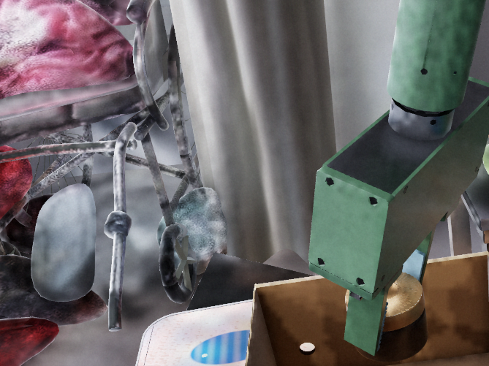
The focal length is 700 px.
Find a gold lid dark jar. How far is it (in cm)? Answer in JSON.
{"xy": [395, 342], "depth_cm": 47.4}
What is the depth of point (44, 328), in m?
1.351
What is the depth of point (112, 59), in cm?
152.8
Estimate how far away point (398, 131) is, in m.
0.397
